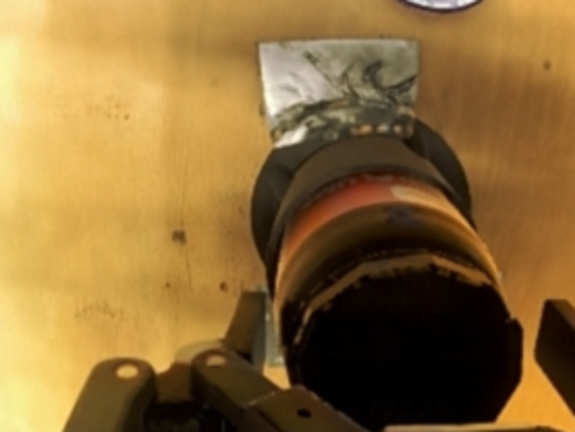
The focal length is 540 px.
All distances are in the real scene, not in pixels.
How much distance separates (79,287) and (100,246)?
1.12 inches

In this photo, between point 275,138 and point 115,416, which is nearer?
point 115,416

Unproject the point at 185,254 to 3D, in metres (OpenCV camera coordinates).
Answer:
(-0.051, 0.019, 0.264)

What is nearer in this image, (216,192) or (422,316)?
(422,316)

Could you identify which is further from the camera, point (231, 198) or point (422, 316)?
point (231, 198)

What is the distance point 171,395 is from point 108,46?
18.5 cm

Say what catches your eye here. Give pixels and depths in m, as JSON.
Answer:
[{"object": "black holder", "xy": [283, 185], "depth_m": 0.227}]

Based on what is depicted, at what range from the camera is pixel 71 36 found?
0.770ft

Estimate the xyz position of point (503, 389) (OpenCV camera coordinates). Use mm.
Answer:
(57, 46, 129)

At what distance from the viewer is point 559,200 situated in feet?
0.810

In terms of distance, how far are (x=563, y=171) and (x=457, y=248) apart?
5.77 inches

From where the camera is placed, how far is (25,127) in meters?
0.248

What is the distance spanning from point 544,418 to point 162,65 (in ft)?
0.958

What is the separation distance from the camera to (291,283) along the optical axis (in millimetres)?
145

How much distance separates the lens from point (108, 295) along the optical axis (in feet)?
0.895

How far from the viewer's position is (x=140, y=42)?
23.5 cm

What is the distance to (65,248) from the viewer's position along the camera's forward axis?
0.266 meters

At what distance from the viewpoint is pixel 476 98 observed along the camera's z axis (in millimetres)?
235
